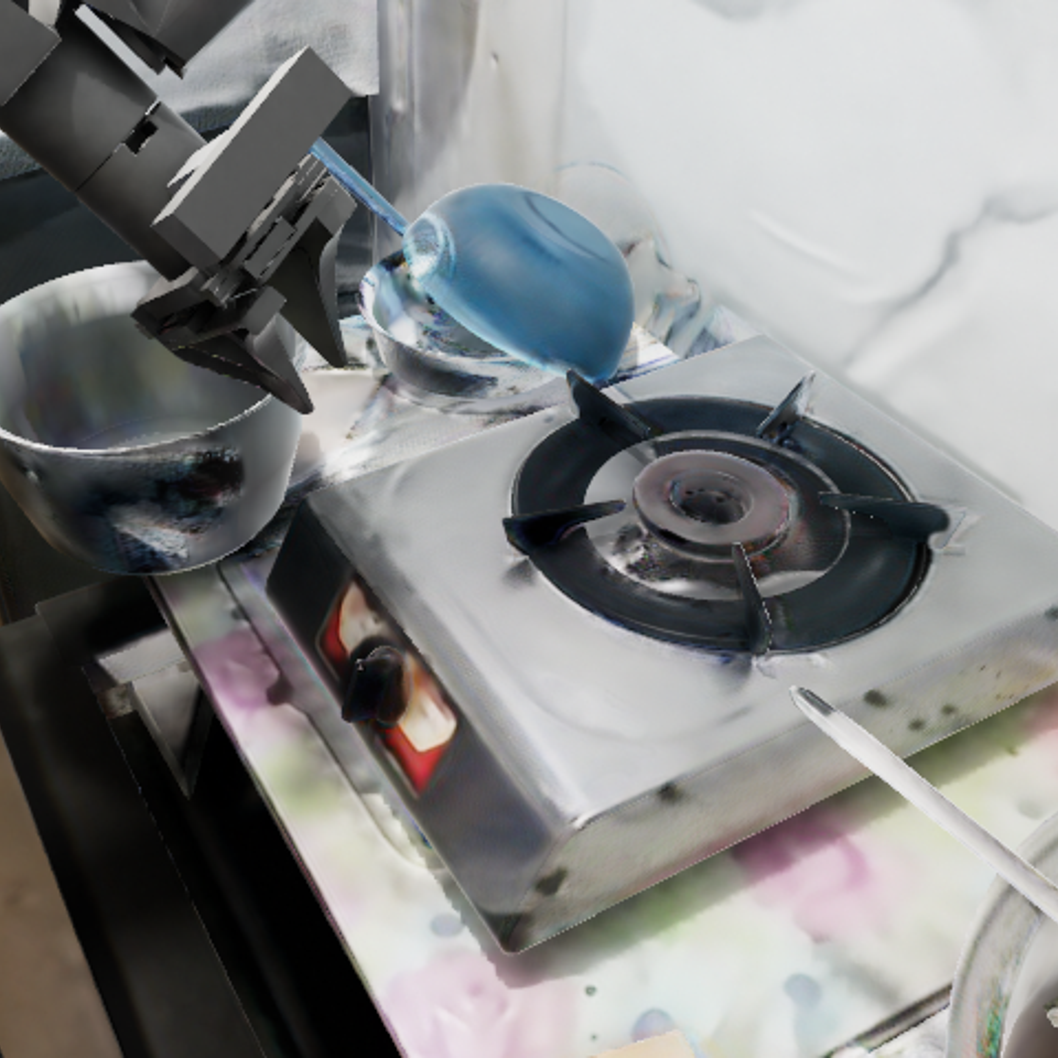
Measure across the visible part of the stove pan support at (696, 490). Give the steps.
True span ≈ 21.6 cm
Endpoints: (564, 424), (909, 597)
Span in the image = √((909 - 564)² + (597 - 424)²) = 386 px
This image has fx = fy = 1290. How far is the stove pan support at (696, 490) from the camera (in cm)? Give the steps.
Distance from the camera = focal length × true span / span in the image = 1290 × 21.6 / 386 = 72.2 cm
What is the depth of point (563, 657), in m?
0.622
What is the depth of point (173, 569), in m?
0.806
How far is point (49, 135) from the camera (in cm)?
53.2
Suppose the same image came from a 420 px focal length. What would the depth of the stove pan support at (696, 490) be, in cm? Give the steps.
Distance from the camera = focal length × true span / span in the image = 420 × 21.6 / 386 = 23.5 cm
